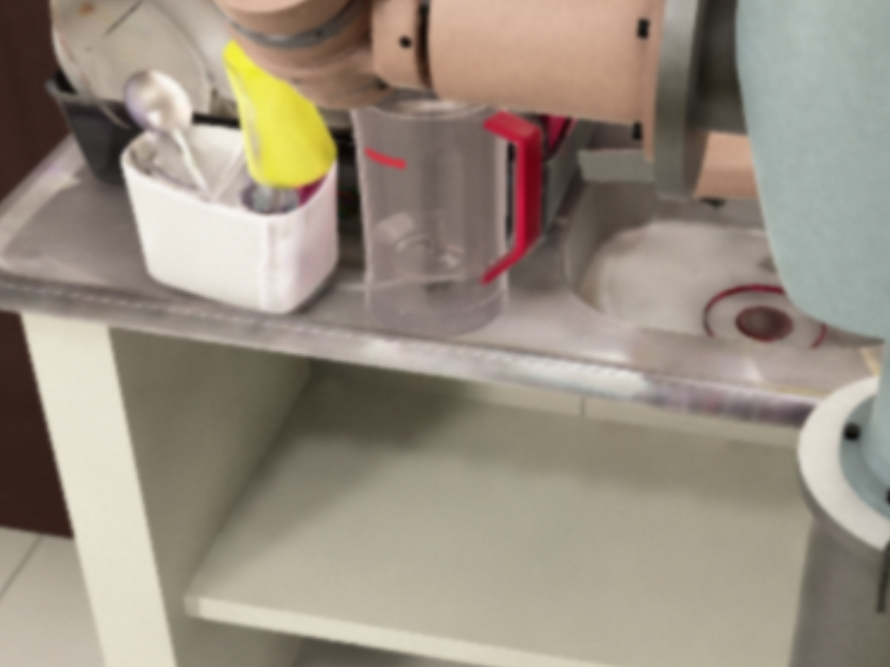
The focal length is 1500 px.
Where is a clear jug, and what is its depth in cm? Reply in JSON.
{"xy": [404, 141], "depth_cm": 123.8}
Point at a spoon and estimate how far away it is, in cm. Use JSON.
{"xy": [155, 115], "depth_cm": 140.4}
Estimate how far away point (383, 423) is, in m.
2.004
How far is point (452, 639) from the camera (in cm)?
170.8
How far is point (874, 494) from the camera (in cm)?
89.3
